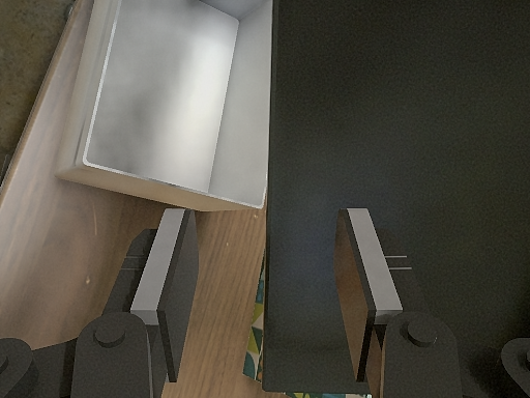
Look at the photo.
how far ahead along the gripper direction is point (x=206, y=297)
Measure in mm. Digits only. Answer: 161
Is the gripper's aim off point (x=90, y=11) by no more than 50 mm? (yes/no) Answer: no
I want to know the distance between the gripper fingertips and point (x=201, y=141). Measure in mm. Digits only. Answer: 245
In gripper-forward terms, how far away is point (x=90, y=11) from the tips, in mm? Digits only. Answer: 238
how far sideways is point (x=206, y=297) from the tool tip
Measure in mm. Digits only. Count right as positive. Answer: -44
